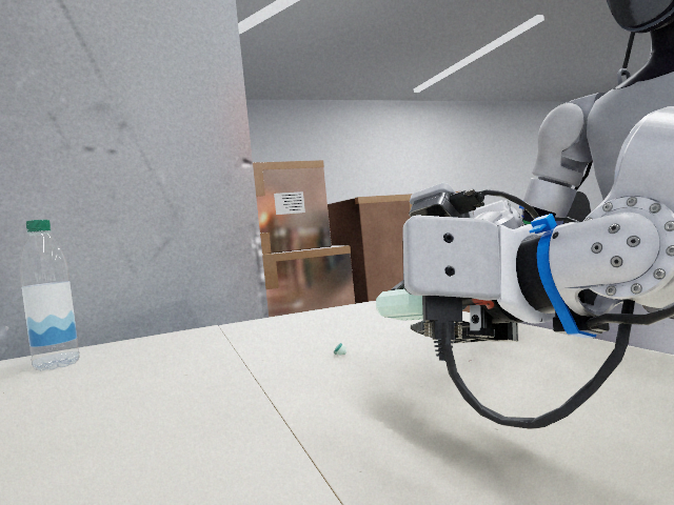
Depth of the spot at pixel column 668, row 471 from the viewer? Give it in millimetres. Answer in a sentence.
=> Along the camera's viewing axis, the spot at pixel column 668, row 471 is 275 mm out.
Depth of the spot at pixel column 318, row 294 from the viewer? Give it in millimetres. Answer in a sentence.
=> Along the camera's viewing axis, the spot at pixel column 318, row 294 is 1540 mm out.
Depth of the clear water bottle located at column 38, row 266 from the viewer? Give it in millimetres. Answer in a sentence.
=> Along the camera's viewing axis, the clear water bottle located at column 38, row 266 is 701 mm out.
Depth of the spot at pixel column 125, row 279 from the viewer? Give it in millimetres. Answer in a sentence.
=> Along the camera's viewing axis, the spot at pixel column 125, row 279 is 1038 mm out.
